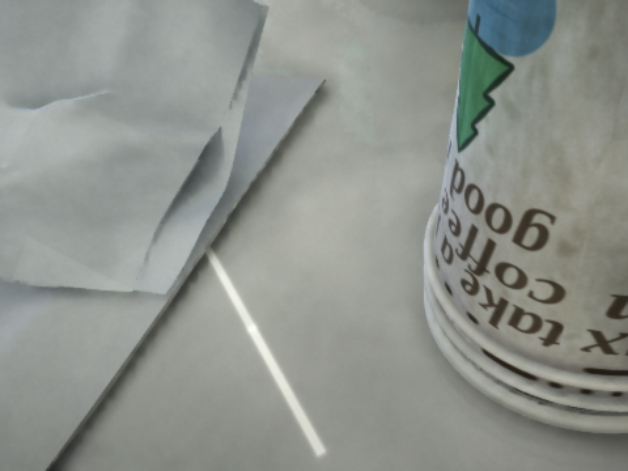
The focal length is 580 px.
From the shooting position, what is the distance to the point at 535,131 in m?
0.11

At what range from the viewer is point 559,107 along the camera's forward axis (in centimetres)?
10.5

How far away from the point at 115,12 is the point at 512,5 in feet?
0.58

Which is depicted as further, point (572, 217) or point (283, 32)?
point (283, 32)

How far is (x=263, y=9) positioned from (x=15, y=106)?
110mm

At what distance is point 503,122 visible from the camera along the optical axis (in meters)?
0.12

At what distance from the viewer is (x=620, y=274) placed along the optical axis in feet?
0.39

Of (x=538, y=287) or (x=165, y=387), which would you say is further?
(x=165, y=387)

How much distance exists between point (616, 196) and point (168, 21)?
0.18m

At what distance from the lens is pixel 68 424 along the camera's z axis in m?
0.18

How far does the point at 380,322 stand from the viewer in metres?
0.19

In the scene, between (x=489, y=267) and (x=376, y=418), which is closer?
(x=489, y=267)

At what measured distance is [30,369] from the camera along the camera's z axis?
191 millimetres

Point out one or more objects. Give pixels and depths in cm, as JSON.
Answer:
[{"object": "crumpled white napkin", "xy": [122, 164], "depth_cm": 21.8}]

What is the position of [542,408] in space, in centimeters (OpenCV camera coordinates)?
(6.0, 4.6, 15.6)

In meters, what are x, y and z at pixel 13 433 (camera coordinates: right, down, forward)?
(-0.093, 0.062, 0.175)

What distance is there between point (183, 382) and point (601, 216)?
0.13 m

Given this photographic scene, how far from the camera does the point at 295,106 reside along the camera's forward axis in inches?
10.98
